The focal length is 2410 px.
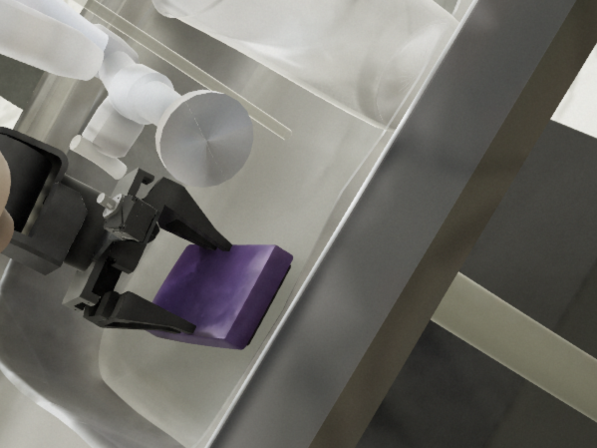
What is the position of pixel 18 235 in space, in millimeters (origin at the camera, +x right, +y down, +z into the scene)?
(-194, 8, 1667)

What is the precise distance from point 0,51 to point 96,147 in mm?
80

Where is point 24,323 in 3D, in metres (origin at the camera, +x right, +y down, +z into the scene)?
(-0.205, 0.075, 1.806)

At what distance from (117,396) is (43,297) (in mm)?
103

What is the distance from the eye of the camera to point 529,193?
2476mm

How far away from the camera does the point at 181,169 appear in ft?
4.413

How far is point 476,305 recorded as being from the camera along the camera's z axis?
5.650 ft

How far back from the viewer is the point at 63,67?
143.8 centimetres

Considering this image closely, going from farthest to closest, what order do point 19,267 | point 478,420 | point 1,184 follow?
point 478,420 → point 19,267 → point 1,184

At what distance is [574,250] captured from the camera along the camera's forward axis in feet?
7.810

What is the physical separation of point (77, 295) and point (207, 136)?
365mm

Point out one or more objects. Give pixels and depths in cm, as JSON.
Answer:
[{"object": "sink basin", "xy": [38, 335], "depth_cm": 180.8}, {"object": "purple sponge", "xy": [228, 305], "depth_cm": 169.3}]

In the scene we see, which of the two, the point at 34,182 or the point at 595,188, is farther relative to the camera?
the point at 595,188

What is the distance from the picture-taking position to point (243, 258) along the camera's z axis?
5.604 ft

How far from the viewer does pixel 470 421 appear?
2376mm

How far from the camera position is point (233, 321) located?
1680mm

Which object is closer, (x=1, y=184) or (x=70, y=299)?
(x=1, y=184)

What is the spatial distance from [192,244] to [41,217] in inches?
5.69
